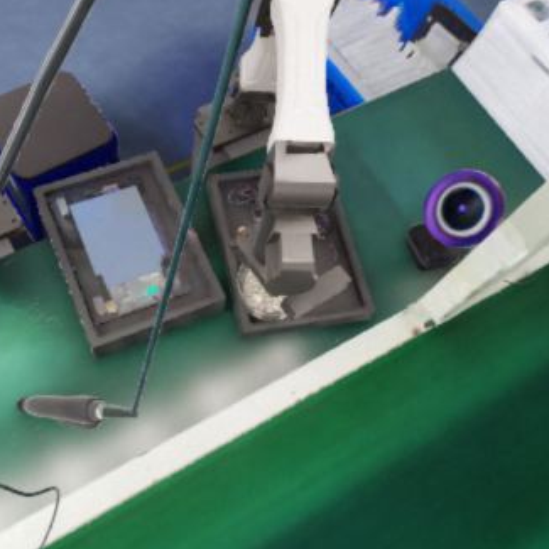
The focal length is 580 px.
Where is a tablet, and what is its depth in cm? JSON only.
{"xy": [122, 272], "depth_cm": 90.7}
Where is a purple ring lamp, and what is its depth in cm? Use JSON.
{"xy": [446, 208], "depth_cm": 91.6}
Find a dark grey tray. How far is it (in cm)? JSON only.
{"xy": [173, 218], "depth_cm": 95.8}
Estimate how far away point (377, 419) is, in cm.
89.5
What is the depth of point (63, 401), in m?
0.734
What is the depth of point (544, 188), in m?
0.631
